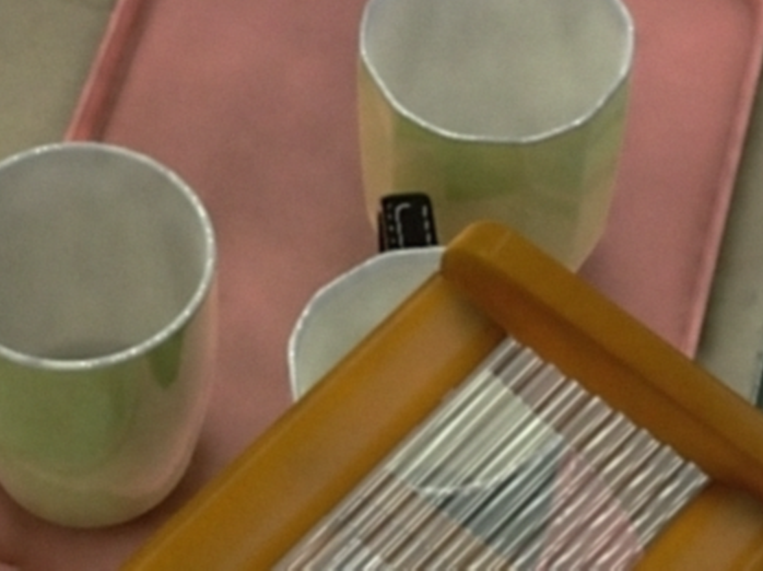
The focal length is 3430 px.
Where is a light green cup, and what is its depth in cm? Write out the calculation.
Pixel: (78, 391)
Edge pixels: (42, 145), (42, 517)
Size in pixels = 517 - 145 = 372 px
Actual size ≈ 11.6 cm
Depth = focal length * actual size / size in pixels = 3430 * 11.6 / 372 = 107.0 cm
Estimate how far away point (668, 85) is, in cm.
117.8
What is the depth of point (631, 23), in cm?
104.7
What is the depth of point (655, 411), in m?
0.739
